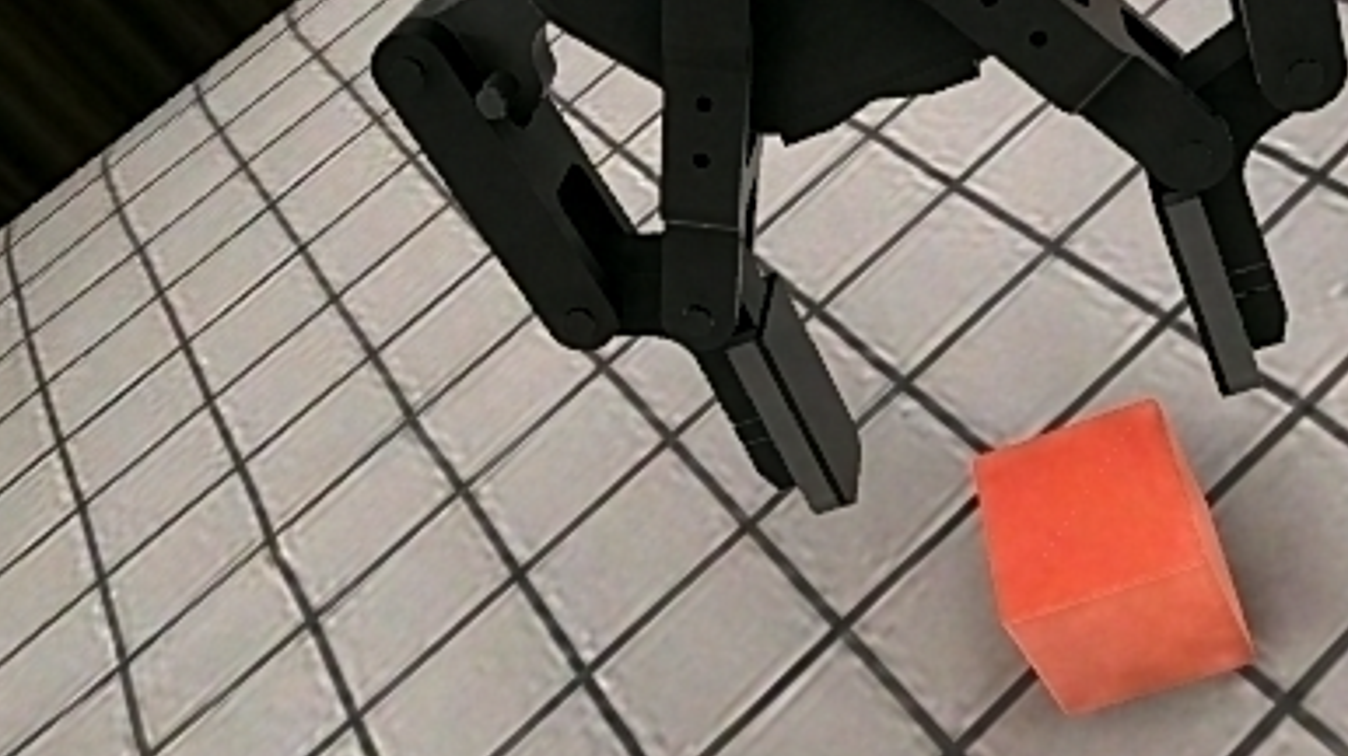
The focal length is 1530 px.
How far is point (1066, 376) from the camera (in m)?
0.328
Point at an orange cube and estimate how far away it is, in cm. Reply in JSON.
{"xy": [1167, 610], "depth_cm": 25.4}
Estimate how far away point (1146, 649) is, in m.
0.261
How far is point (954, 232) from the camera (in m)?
0.373
